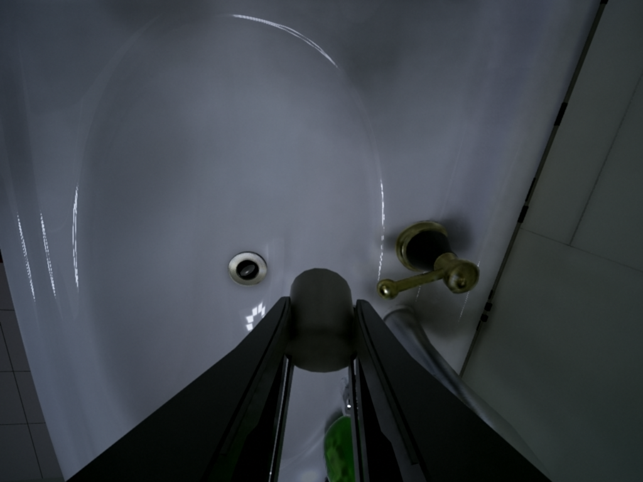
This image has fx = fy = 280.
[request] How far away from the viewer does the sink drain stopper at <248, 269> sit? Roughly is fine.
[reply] 45 centimeters
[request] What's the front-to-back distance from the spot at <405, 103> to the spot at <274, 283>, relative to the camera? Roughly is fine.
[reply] 20 centimeters
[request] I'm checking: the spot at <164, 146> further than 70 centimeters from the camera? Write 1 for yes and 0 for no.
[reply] 0
